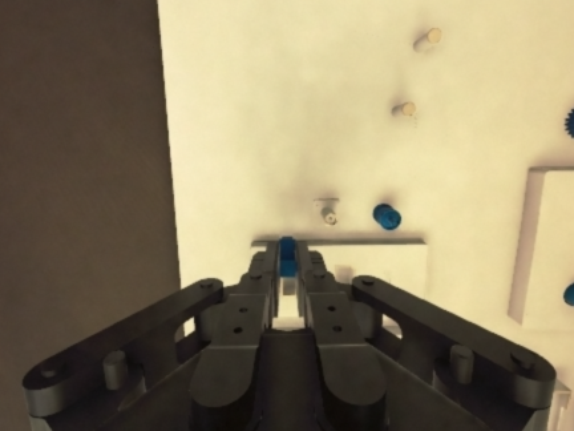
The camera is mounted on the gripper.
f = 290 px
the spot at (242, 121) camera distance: 18 cm.
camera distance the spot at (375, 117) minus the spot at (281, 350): 10 cm.
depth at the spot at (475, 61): 17 cm.
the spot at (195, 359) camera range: 8 cm.
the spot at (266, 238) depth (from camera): 20 cm.
